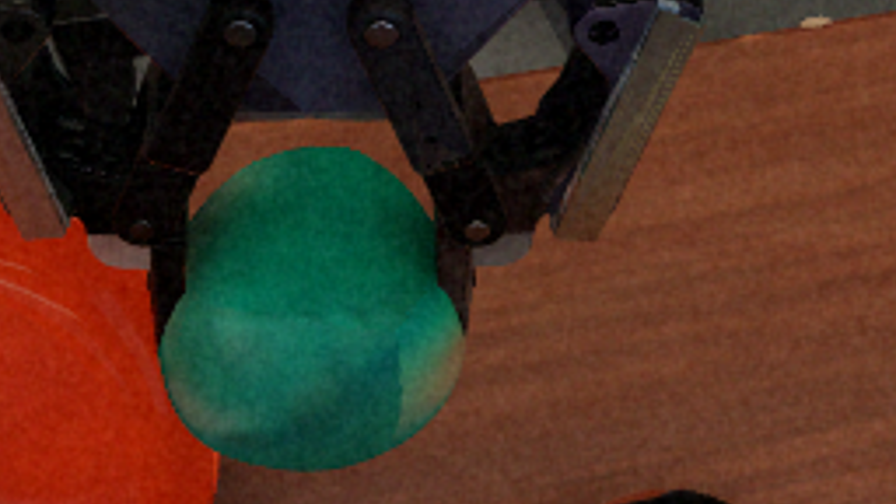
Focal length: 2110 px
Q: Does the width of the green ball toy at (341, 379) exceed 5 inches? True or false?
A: false
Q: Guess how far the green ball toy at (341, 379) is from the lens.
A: roughly 16.1 inches
